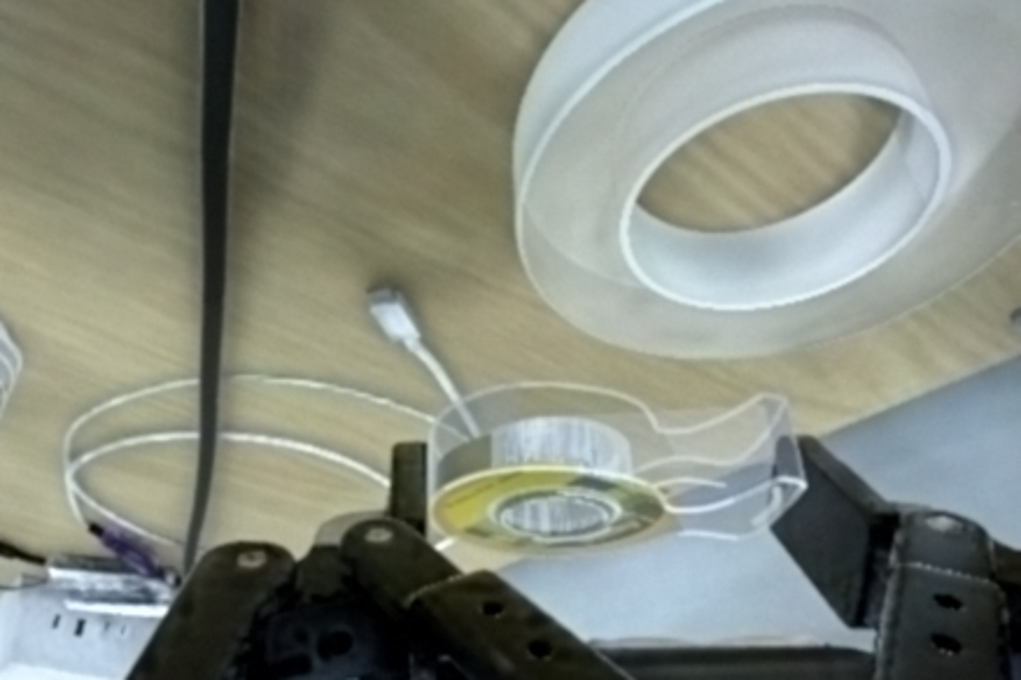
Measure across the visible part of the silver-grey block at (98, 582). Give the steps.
Real span ~ 8.5 cm
Opposite edges: (46, 582), (174, 582)
Apparent span = 174 - 46 = 128 px
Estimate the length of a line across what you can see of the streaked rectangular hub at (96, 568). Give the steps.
Real span ~ 7.1 cm
Opposite edges: (49, 563), (162, 575)
Apparent span = sqrt((162 - 49)**2 + (575 - 563)**2) = 114 px
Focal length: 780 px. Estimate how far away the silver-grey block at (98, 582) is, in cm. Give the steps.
Distance from the camera = focal length * real span / apparent span = 780 * 8.5 / 128 = 51.8 cm
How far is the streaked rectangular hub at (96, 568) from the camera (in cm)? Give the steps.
Distance from the camera = focal length * real span / apparent span = 780 * 7.1 / 114 = 48.6 cm
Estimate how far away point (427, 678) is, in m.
0.10
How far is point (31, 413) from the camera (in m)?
0.35
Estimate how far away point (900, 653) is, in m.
0.08
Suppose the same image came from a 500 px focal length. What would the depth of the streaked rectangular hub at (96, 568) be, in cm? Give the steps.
Distance from the camera = focal length * real span / apparent span = 500 * 7.1 / 114 = 31.1 cm
